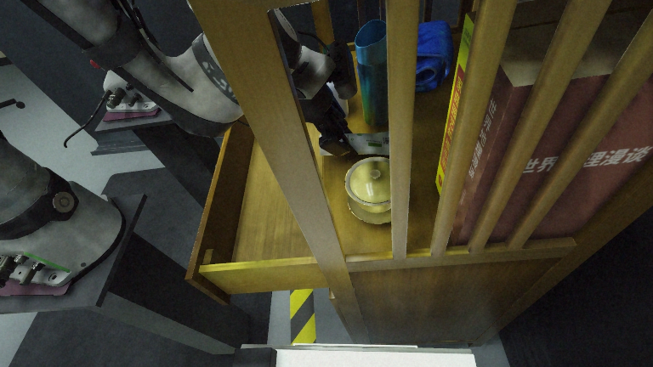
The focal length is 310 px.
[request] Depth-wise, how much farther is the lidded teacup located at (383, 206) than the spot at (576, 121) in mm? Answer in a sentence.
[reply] The camera's distance to the lidded teacup located at (383, 206) is greater than its distance to the spot at (576, 121) by 208 mm.
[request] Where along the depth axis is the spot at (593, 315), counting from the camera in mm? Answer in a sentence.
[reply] From where the picture was taken, the spot at (593, 315) is about 795 mm away.
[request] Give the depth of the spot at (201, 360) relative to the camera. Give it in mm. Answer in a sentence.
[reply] The spot at (201, 360) has a depth from the camera of 1169 mm.
